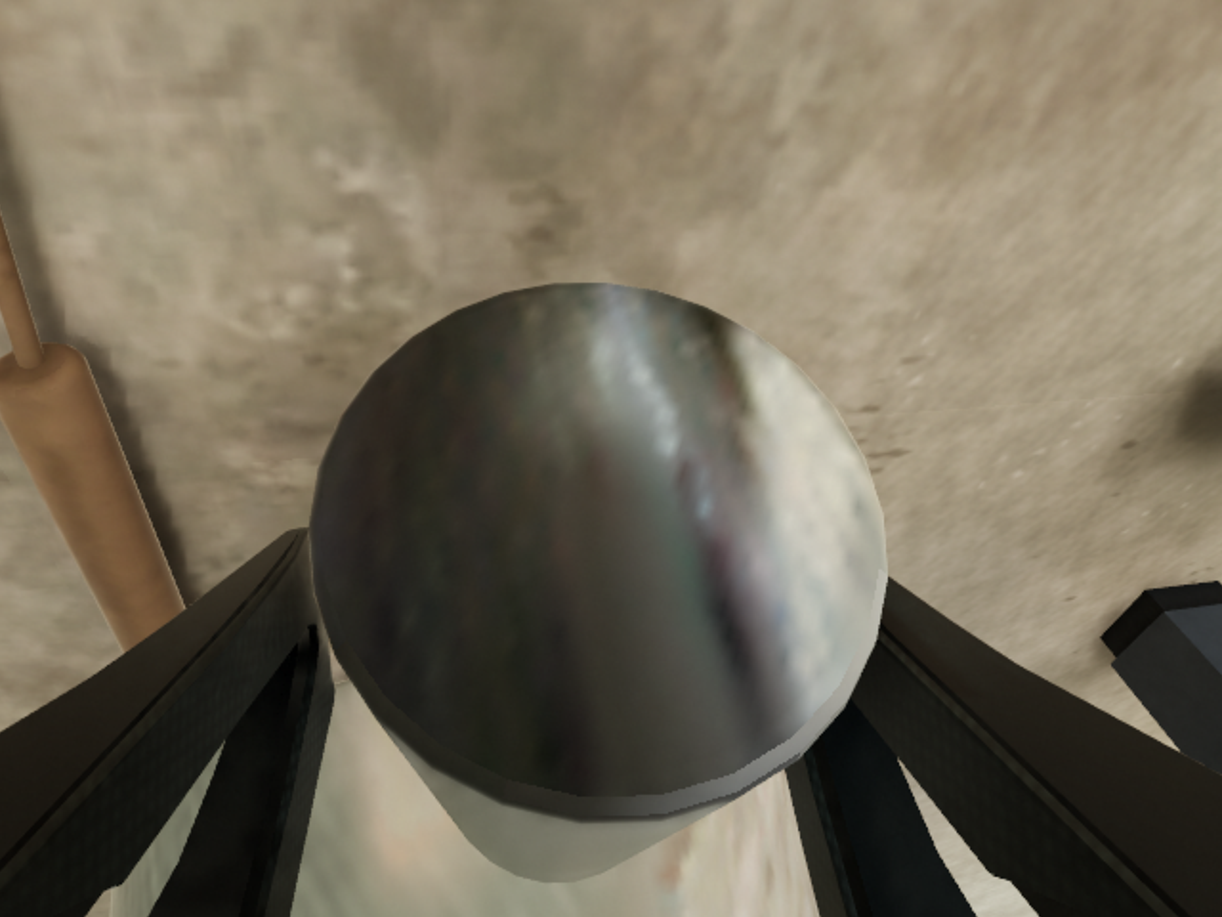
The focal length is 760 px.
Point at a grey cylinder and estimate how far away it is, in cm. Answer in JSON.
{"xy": [527, 501], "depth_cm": 6.6}
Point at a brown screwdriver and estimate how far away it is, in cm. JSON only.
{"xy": [126, 585], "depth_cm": 19.3}
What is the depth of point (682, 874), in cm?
24.2
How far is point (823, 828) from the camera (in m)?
0.079
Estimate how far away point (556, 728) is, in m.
0.056
